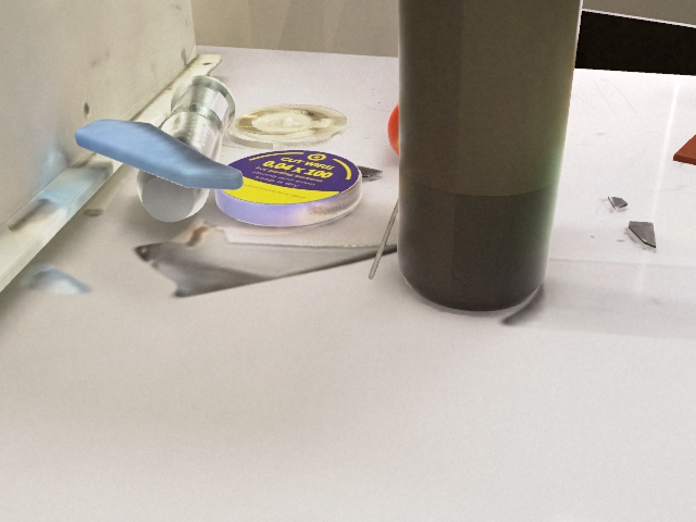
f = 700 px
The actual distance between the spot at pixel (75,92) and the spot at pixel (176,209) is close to 6.3 cm.
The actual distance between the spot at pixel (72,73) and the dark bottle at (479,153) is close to 15.2 cm.
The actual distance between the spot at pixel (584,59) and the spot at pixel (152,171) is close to 108.1 cm.
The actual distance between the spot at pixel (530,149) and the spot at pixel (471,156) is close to 1.3 cm.
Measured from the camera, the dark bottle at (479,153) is 15.8 cm away.
